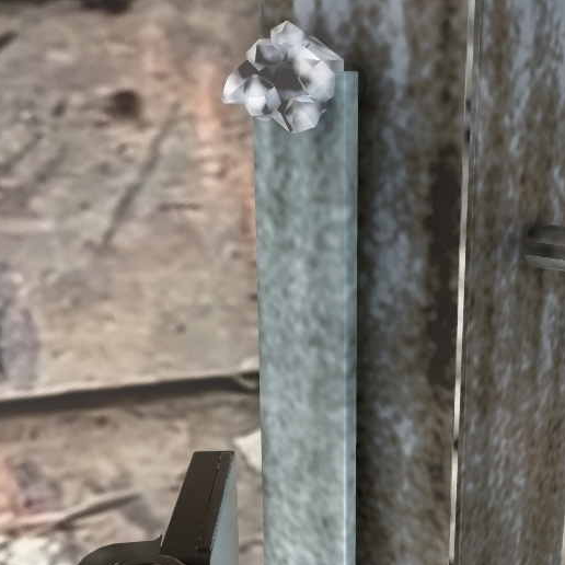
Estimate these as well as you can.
The distance from the fingertips to point x=555, y=427 is 24 mm.
